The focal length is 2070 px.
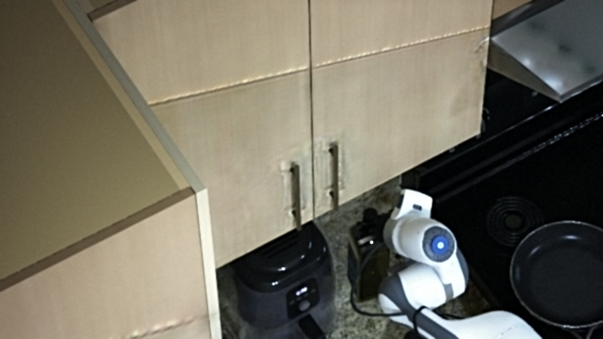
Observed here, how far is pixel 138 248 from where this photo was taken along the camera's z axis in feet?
10.36

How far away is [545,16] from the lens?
4069mm

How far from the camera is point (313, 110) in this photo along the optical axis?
3882 millimetres

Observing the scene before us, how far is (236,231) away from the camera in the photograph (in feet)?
13.32

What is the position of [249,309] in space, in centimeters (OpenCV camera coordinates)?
(-11.3, 30.3, 449.4)

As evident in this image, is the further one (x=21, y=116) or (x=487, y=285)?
(x=487, y=285)

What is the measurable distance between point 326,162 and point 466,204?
33.82 inches

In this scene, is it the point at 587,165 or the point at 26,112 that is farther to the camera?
the point at 587,165

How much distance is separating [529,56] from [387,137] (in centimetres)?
32.2

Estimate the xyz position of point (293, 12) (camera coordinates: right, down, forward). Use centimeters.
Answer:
(-1.4, -27.3, 360.7)

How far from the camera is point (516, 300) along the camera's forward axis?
4.69 metres

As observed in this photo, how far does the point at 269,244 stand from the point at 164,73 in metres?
1.00

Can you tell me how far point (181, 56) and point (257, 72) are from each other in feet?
0.67

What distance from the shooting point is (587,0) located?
409.4cm

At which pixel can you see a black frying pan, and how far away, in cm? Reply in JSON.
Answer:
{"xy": [550, 268], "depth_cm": 471.7}

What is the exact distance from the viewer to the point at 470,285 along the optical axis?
15.663 feet

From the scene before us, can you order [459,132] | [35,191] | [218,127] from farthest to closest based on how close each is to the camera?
[459,132]
[218,127]
[35,191]

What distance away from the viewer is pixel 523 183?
4.86 metres
